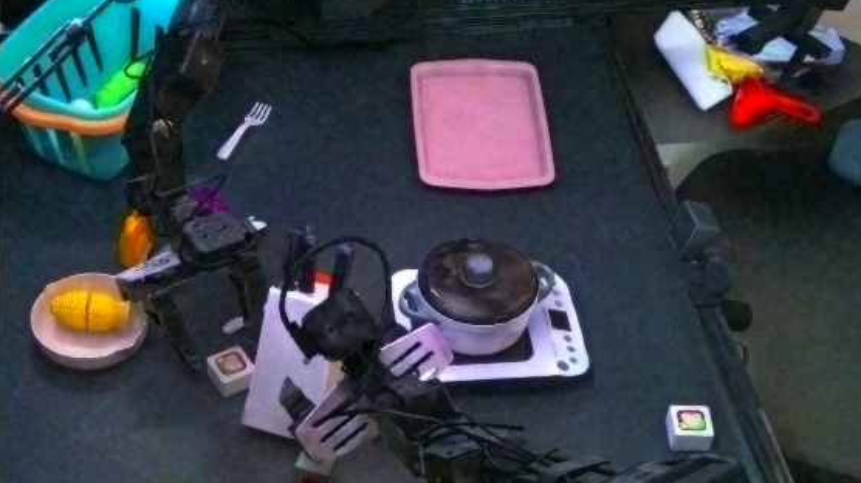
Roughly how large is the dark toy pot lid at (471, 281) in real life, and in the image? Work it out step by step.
Real size ≈ 11.6 cm
Opposite edges: (418, 281), (538, 281)
Size in the image = 538 - 418 = 120 px
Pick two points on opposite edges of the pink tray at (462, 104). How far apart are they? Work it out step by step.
Real size ≈ 15.2 cm
Opposite edges: (415, 130), (546, 118)
Size in the image = √((546 - 415)² + (130 - 118)²) = 132 px
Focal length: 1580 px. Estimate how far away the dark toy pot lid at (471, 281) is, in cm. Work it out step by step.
Distance = focal length · real size / size in the image = 1580 · 11.6 / 120 = 152.7 cm
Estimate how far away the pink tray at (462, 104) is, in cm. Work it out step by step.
Distance = focal length · real size / size in the image = 1580 · 15.2 / 132 = 181.9 cm
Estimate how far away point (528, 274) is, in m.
1.518
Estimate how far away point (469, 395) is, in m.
1.546
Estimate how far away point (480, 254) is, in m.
1.512
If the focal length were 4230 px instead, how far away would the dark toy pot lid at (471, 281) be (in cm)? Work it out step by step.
Distance = focal length · real size / size in the image = 4230 · 11.6 / 120 = 408.9 cm
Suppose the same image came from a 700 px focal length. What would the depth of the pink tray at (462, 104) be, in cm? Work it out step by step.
Distance = focal length · real size / size in the image = 700 · 15.2 / 132 = 80.6 cm
